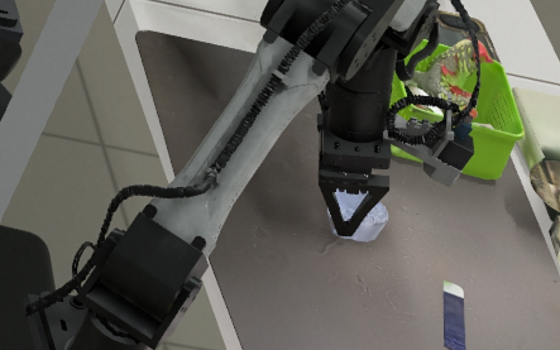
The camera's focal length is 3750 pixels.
Please report the distance between the lens and the dark blue strip @ (451,300). Measure in meters. Digits only.
=> 3.62
What's the distance from my viewpoint to the spot at (218,162)? Measure in meters. Digits only.
=> 3.20
Who's closer to the camera, the spot at (445,191) or the spot at (168,241)?
=> spot at (168,241)
